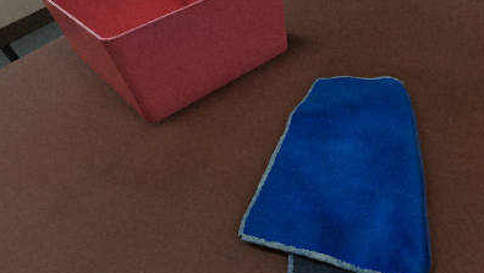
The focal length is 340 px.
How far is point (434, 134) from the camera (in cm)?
33.1
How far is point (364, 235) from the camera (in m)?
0.254
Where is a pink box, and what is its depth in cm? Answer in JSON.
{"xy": [185, 4], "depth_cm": 66.7}
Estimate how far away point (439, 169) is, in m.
0.300
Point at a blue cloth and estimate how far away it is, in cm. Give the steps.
Position in the image: (317, 213)
Endpoints: (257, 186), (425, 186)
Size in the image = 425 - 257 = 168 px
True size ≈ 14.0 cm
Distance = focal length * true size / size in the image = 340 * 14.0 / 168 = 28.3 cm
